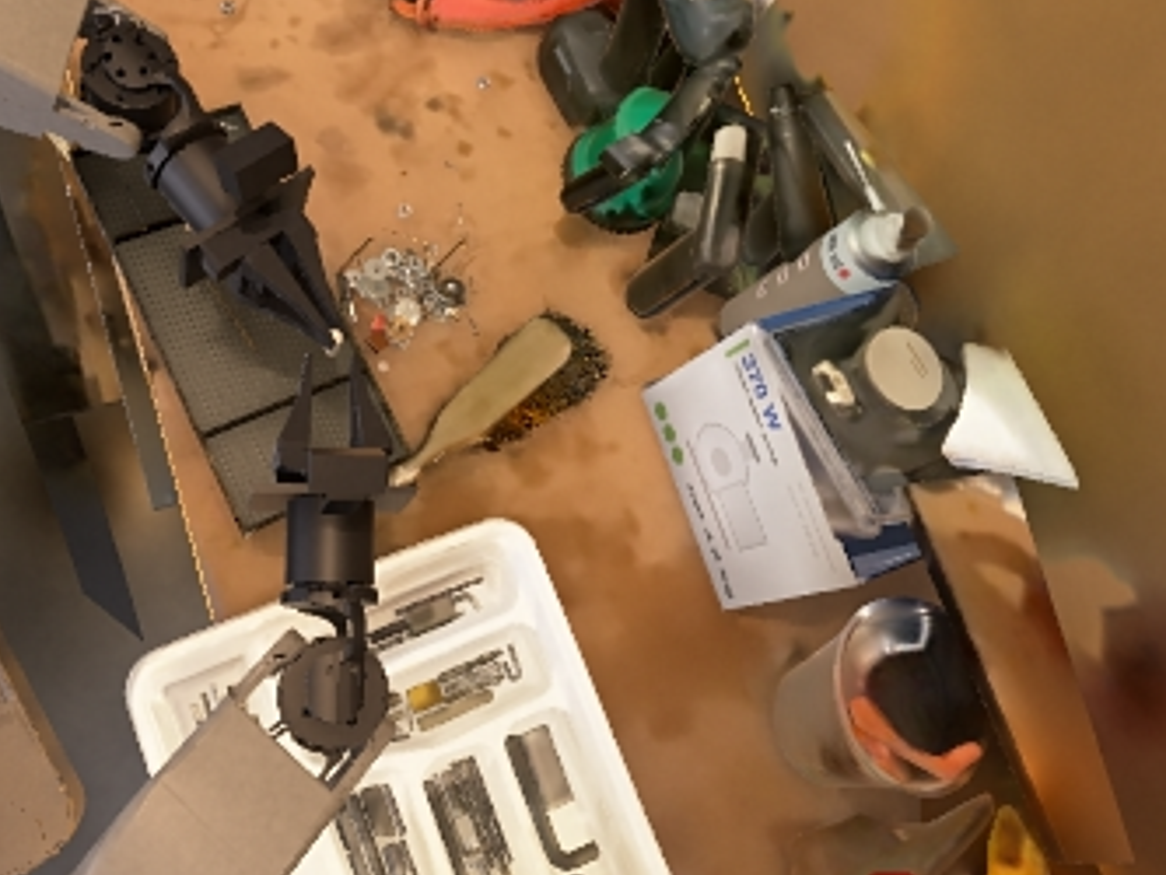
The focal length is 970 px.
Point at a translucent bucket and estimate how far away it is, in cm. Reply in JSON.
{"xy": [894, 652], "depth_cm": 77.6}
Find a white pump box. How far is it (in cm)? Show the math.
Pixel: (768, 491)
Endpoints: (682, 502), (1018, 367)
Apparent size = √((1018 - 682)² + (502 - 367)²) = 362 px
True size ≈ 29.0 cm
Depth = focal length · true size / apparent size = 970 · 29.0 / 362 = 77.7 cm
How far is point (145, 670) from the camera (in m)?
0.652
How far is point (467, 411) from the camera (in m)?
0.808
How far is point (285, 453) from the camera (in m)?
0.604
